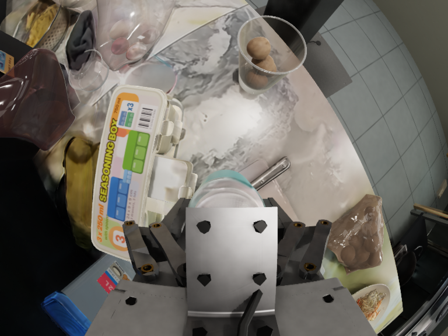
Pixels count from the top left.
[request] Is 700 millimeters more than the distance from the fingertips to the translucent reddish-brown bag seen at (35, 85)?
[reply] yes
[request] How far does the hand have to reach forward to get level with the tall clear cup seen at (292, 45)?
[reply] 82 millimeters
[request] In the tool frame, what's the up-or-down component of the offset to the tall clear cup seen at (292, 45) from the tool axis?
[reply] up: 189 millimeters
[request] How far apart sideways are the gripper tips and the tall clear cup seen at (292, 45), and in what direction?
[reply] right: 90 millimeters
